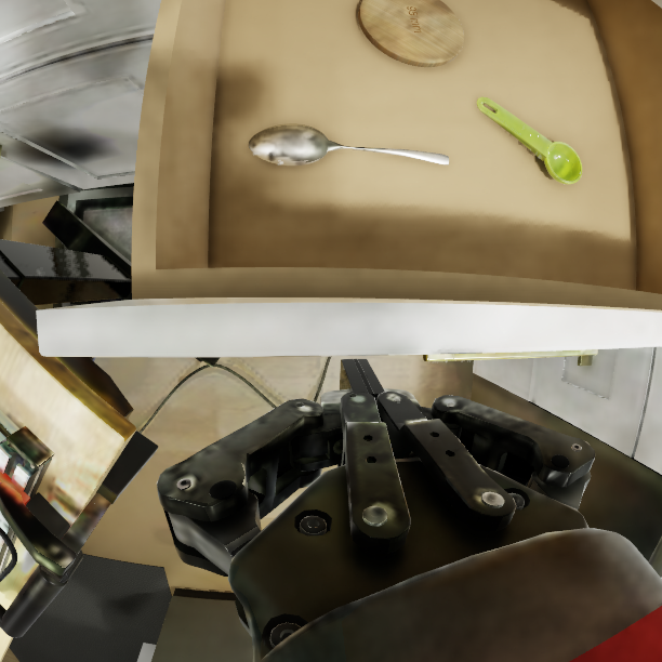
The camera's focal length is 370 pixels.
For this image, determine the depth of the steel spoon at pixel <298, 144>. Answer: around 0.249 m
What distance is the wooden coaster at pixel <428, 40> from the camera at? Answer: around 0.249 m
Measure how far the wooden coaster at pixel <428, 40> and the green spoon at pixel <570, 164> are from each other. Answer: around 0.171 m
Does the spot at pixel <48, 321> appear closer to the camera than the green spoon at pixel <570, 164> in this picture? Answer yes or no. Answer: yes
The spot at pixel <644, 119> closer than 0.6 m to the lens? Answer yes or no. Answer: yes
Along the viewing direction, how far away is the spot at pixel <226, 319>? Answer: around 0.123 m
